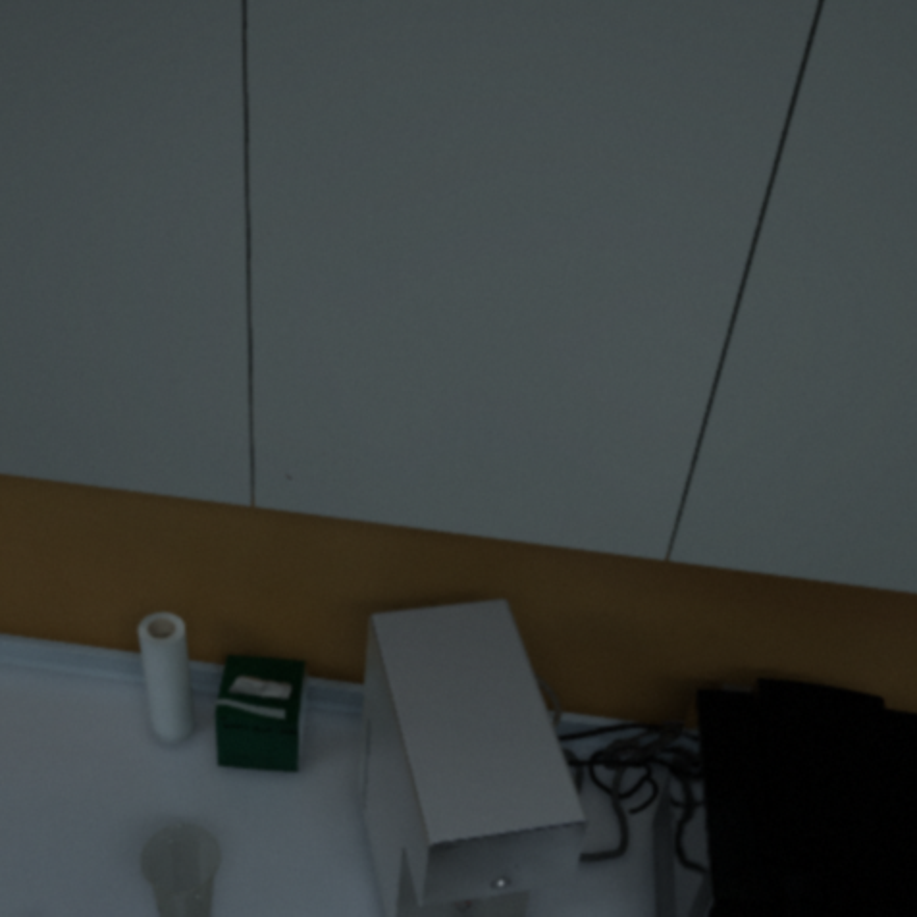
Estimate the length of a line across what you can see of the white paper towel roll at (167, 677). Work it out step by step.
Real size: about 6.5 cm
Endpoints: (144, 681), (190, 675)
Apparent size = sqrt((190 - 144)^2 + (681 - 675)^2) = 46 px
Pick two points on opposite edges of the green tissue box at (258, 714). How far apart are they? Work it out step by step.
Real size: about 15.8 cm
Endpoints: (254, 768), (263, 657)
Apparent size = sqrt((263 - 254)^2 + (768 - 657)^2) = 111 px
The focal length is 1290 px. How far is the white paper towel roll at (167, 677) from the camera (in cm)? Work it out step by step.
Depth = focal length * real size / apparent size = 1290 * 6.5 / 46 = 182.3 cm
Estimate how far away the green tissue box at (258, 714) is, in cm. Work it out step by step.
Depth = focal length * real size / apparent size = 1290 * 15.8 / 111 = 183.6 cm
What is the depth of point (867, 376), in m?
1.090
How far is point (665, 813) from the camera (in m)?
1.717
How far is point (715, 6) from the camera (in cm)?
91.1
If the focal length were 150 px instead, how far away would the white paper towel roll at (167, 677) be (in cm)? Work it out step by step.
Depth = focal length * real size / apparent size = 150 * 6.5 / 46 = 21.2 cm
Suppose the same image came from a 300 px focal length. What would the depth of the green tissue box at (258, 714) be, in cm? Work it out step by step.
Depth = focal length * real size / apparent size = 300 * 15.8 / 111 = 42.7 cm
